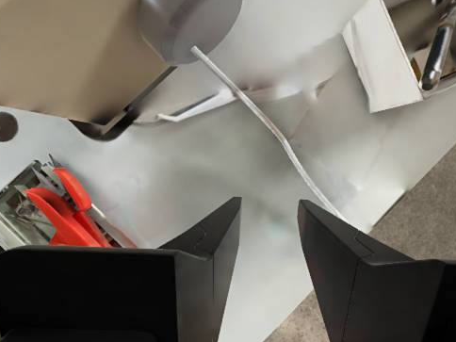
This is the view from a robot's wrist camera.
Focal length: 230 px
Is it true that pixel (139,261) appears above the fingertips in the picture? no
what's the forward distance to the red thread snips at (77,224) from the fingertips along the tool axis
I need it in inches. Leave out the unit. 2.4
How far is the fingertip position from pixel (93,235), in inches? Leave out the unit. 6.1
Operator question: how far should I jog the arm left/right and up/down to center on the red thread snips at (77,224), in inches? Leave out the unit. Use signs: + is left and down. (+5.7, +1.9)
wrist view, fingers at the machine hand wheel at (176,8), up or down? up
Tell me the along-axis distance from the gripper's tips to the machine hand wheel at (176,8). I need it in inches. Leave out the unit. 0.9
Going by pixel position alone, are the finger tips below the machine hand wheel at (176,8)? yes
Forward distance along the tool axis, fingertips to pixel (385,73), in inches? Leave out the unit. 3.3
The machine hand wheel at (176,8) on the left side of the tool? yes
